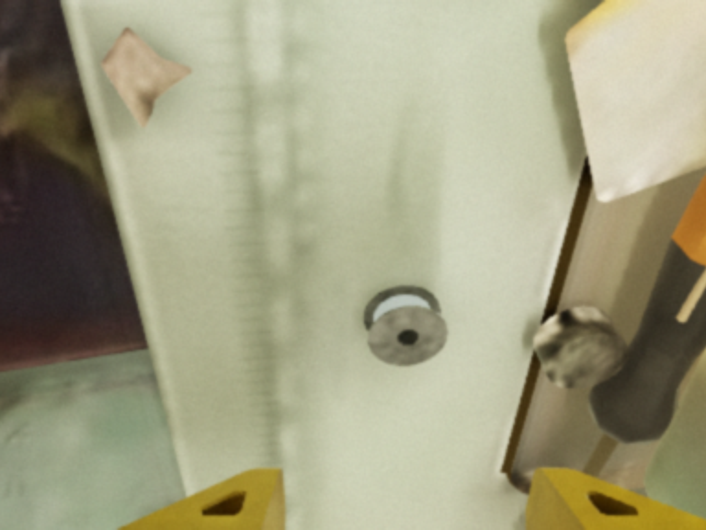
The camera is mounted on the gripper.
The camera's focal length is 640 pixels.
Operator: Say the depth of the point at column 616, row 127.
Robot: 0.135 m.
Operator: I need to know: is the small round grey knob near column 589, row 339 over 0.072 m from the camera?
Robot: Yes.
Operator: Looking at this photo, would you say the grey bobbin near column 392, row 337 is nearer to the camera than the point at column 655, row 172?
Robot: No.
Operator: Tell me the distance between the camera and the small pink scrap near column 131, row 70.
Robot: 0.122 m.
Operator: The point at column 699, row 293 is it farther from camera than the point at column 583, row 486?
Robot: Yes.
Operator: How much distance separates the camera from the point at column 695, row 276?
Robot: 0.154 m.
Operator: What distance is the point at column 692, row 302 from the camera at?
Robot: 0.157 m.
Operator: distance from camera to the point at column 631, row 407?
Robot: 0.180 m.
